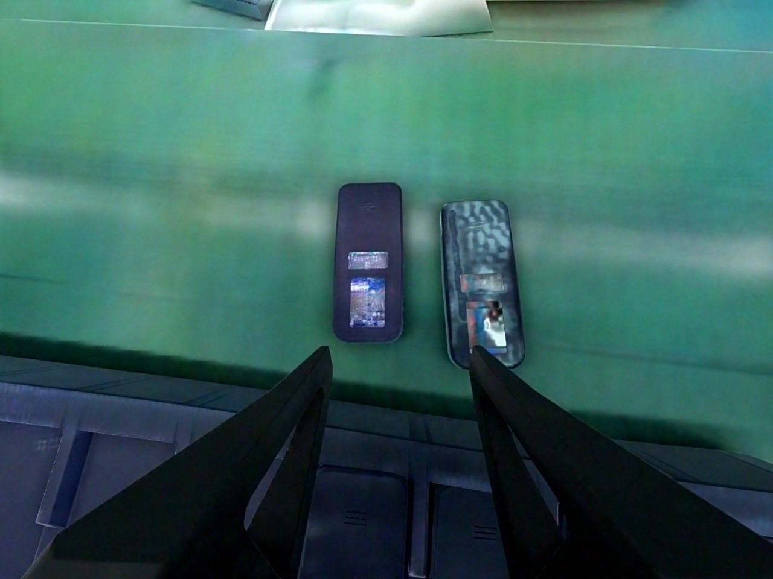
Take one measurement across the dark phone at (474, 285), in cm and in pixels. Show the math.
Physical size ≈ 4.9 cm
Opposite edges: (442, 288), (518, 282)
Apparent size = √((518 - 442)² + (288 - 282)²) = 76 px
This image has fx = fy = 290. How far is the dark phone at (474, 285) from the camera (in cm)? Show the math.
Depth = focal length · physical size / apparent size = 290 · 4.9 / 76 = 18.7 cm
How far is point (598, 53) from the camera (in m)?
0.242
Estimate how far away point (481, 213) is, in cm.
20.0
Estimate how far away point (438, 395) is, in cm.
19.2
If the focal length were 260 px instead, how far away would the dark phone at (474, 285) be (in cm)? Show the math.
Depth = focal length · physical size / apparent size = 260 · 4.9 / 76 = 16.8 cm
